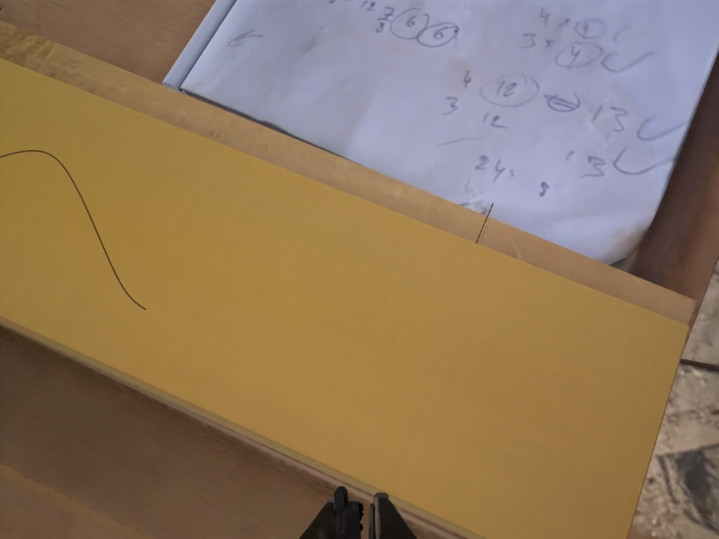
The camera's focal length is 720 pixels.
Is the surface at column 69, row 88 further back in the scene than the surface at column 455, row 407? True or false? -> true
Please give distance of the surface at column 207, row 130 from the yellow wooden plank at column 123, row 276. Give it in centimeters. Round it. Number only. -> 7
Between the surface at column 69, row 88 and the surface at column 672, row 316, what's the distance in centimeters? Round it. Number only. -> 19
How far do you reckon the surface at column 28, row 246 is from the surface at column 449, row 515 in centimeters? Round it. Number only. -> 13
What's the depth of the surface at column 207, row 130 in this frame in centimeters? Round it. Number only. -> 24
In this image, is the yellow wooden plank at column 123, row 276 over 8 cm away from the camera? True or false? -> true
What's the distance to the surface at column 449, row 515 from the camera position in centimeters? Round it. Number only. -> 17
